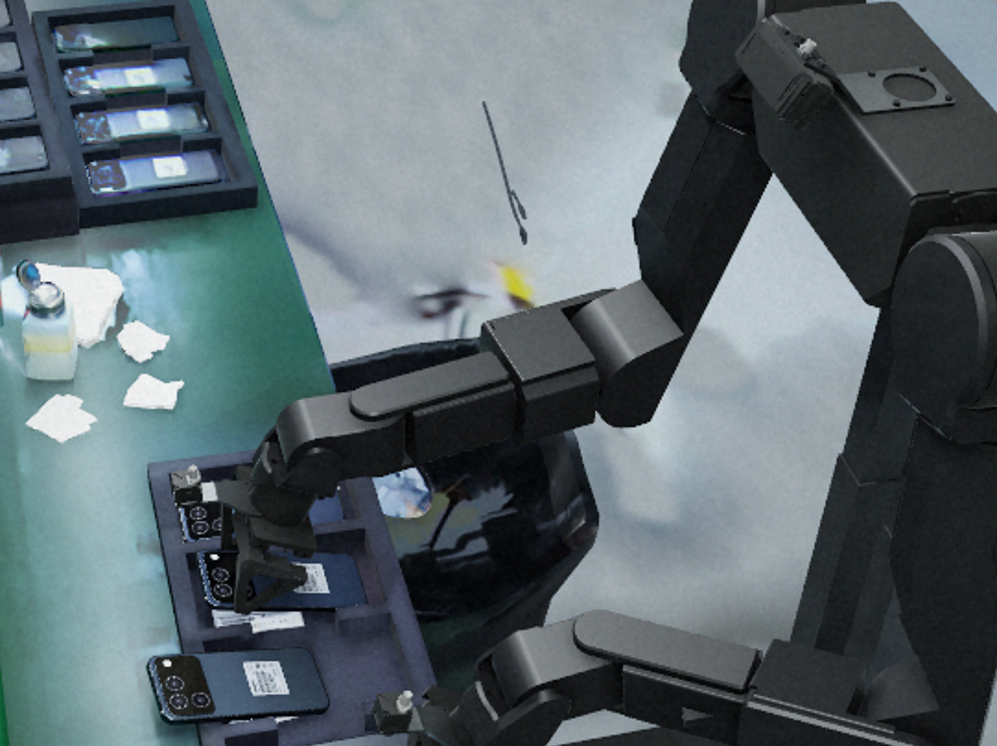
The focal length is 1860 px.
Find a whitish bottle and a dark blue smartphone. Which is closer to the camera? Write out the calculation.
Whitish bottle: at (50, 338), depth ≈ 200.7 cm
Dark blue smartphone: at (231, 682), depth ≈ 169.0 cm
Comparison: 169.0 < 200.7
Answer: dark blue smartphone
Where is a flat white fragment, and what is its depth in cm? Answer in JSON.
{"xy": [150, 395], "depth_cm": 202.7}
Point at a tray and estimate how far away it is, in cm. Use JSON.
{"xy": [111, 209], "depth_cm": 226.1}
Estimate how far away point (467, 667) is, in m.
2.297
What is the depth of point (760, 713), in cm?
141.8
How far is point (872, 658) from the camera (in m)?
1.728
